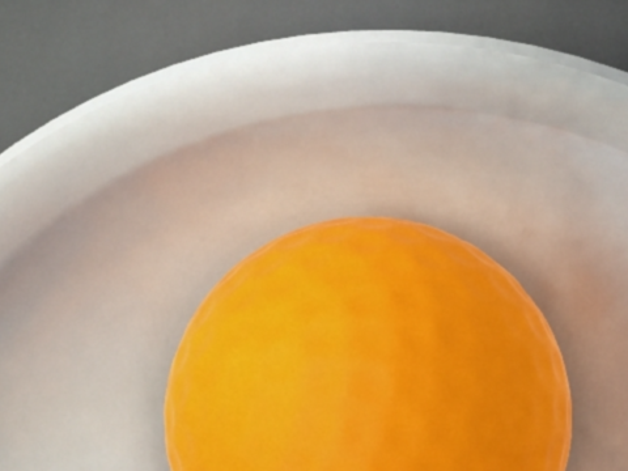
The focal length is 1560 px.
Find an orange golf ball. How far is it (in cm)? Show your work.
Position in the image: (373, 414)
Opposite edges: (165, 419), (571, 419)
Size in pixels = 571 - 165 = 406 px
Actual size ≈ 3.7 cm
Distance from the camera = focal length × actual size / size in pixels = 1560 × 3.7 / 406 = 14.2 cm
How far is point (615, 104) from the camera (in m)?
0.122
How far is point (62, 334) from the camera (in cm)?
15.2
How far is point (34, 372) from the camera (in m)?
0.153
